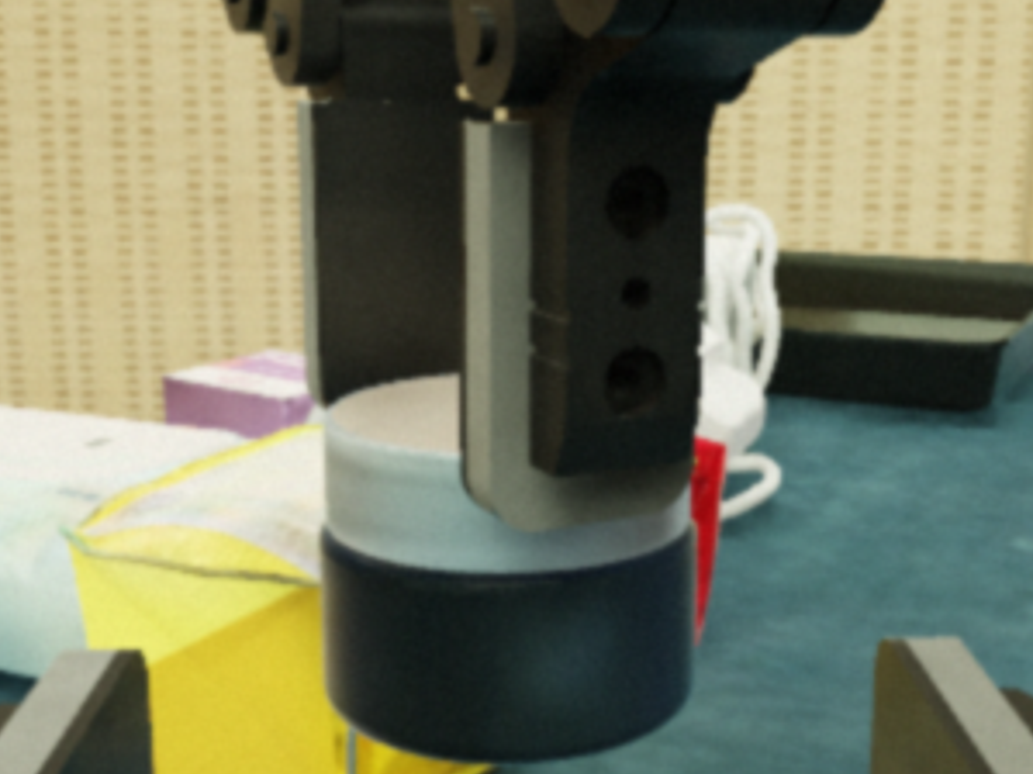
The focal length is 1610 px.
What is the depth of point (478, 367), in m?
0.146
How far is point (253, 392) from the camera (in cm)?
64.0
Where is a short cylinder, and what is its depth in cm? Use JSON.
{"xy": [561, 654], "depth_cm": 16.0}
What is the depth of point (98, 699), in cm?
13.3
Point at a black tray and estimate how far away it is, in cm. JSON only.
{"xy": [823, 354], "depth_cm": 80.8}
